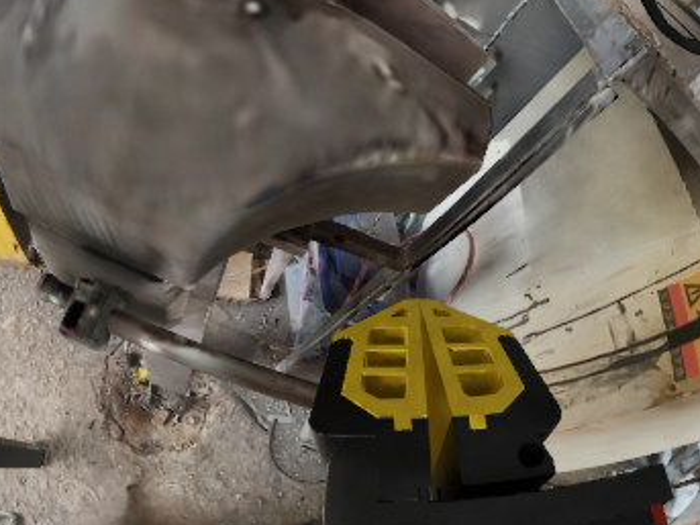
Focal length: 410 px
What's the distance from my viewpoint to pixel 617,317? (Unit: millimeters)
373
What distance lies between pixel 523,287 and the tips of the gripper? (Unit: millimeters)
429
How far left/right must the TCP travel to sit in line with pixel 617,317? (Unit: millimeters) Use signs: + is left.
-235
